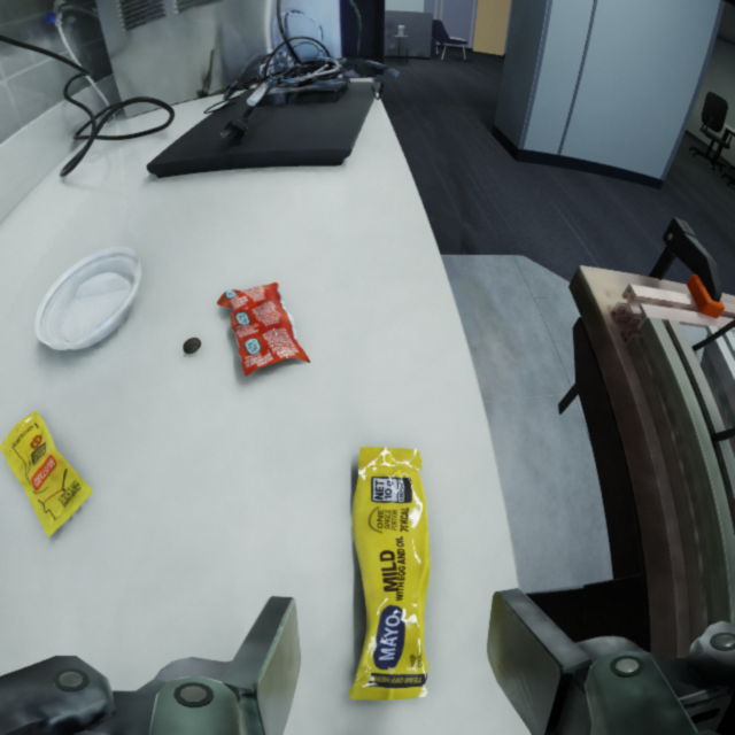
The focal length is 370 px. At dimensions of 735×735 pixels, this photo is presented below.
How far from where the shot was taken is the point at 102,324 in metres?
0.187

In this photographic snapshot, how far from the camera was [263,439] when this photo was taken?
0.542 ft

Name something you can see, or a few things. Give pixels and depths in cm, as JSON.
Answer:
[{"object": "small yellow packet", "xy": [32, 443], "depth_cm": 15.1}, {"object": "white lid", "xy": [74, 310], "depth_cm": 21.3}, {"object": "black cable", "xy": [167, 108], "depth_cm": 37.1}, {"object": "yellow sauce packet", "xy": [385, 488], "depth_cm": 14.6}, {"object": "red sauce packet", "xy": [269, 315], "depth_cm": 19.5}]

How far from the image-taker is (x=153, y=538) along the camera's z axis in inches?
5.35

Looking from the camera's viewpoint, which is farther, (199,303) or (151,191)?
(151,191)

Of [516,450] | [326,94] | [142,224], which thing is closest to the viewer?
[142,224]

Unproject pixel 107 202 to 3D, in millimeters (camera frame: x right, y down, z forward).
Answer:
(-287, -182, 311)

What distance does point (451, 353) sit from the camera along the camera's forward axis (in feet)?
0.633

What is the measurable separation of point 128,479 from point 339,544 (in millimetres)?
108

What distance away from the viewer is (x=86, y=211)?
1.003ft

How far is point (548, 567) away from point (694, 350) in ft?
2.945

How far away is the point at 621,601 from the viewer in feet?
0.632

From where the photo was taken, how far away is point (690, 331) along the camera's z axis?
0.704ft

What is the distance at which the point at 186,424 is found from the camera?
0.553 feet

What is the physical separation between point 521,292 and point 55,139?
1.590 meters

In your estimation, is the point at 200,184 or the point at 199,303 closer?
the point at 199,303

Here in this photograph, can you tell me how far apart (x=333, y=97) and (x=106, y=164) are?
33.8cm

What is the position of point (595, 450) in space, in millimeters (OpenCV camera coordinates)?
(199, 73, 276)
